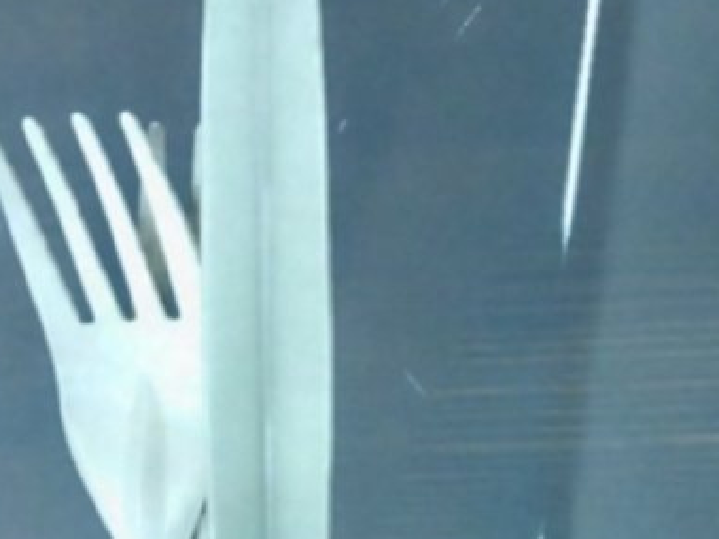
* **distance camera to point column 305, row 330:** 6.9 cm
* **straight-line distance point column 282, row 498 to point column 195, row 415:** 4.8 cm
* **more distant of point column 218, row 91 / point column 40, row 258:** point column 40, row 258
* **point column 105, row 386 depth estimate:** 11.9 cm
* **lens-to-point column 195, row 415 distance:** 11.8 cm
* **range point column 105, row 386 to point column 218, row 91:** 6.7 cm
